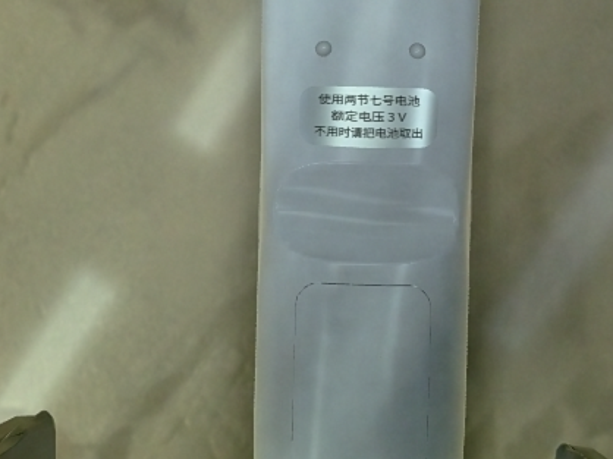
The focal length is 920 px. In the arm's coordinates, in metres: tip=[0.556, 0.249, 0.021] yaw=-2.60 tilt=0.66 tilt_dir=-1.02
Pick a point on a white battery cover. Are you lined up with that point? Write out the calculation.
White battery cover: pixel (364, 408)
Where the gripper would land if lowered vertically: (307, 356)
Error right in the picture ≈ 0.012 m
Error up in the picture ≈ -0.009 m
Picture right, in the arm's axes = (cos(yaw), sin(yaw)) = (cos(-2.60), sin(-2.60)) = (-0.857, -0.516)
Picture up, in the arm's axes = (-sin(yaw), cos(yaw)) = (0.516, -0.857)
Move = error right × picture right + error up × picture up = 0.012 × (-0.857, -0.516) + (-0.009) × (0.516, -0.857) = (-0.015, 0.002) m
Goal = tip + move = (0.556, 0.249) + (-0.015, 0.002) = (0.541, 0.251) m
Length of the move = √((-0.015)² + 0.002²) = 0.015 m
Lined up (within 0.02 m)? 0.015 < 0.02, so yes
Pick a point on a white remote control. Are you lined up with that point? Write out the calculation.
White remote control: pixel (355, 176)
Where the gripper would land if lowered vertically: (307, 356)
Error right in the picture ≈ 0.008 m
Error up in the picture ≈ 0.037 m
Picture right, in the arm's axes = (cos(yaw), sin(yaw)) = (cos(-2.60), sin(-2.60)) = (-0.857, -0.516)
Picture up, in the arm's axes = (-sin(yaw), cos(yaw)) = (0.516, -0.857)
Move = error right × picture right + error up × picture up = 0.008 × (-0.857, -0.516) + 0.037 × (0.516, -0.857) = (0.012, -0.036) m
Goal = tip + move = (0.556, 0.249) + (0.012, -0.036) = (0.568, 0.213) m
Length of the move = √(0.012² + (-0.036)²) = 0.038 m
Lined up (within 0.02 m)? 0.038 ≥ 0.02, so no
